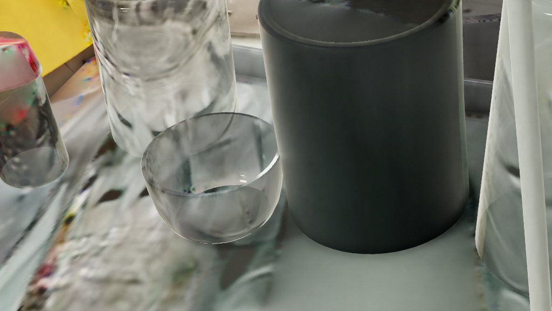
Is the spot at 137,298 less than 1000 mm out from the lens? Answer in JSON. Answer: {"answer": true}
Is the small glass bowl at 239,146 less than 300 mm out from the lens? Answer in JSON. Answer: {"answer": false}
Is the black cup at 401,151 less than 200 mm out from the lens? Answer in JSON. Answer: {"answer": false}
